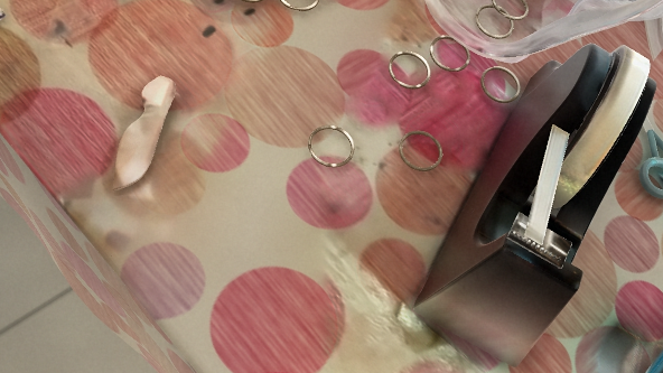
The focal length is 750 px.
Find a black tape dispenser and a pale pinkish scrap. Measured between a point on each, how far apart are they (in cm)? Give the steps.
Black tape dispenser: at (465, 290), depth ~ 33.9 cm
Pale pinkish scrap: at (158, 91), depth ~ 37.0 cm
Gap in the image plane ~ 18.0 cm
Depth gap = 37.0 - 33.9 = 3.1 cm
Straight-line distance = sqrt(gap in the image plane**2 + depth gap**2) = sqrt(18.0**2 + 3.1**2) = 18.3 cm
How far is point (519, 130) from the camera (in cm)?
39.4
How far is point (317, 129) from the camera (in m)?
0.395
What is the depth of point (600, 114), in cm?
32.3
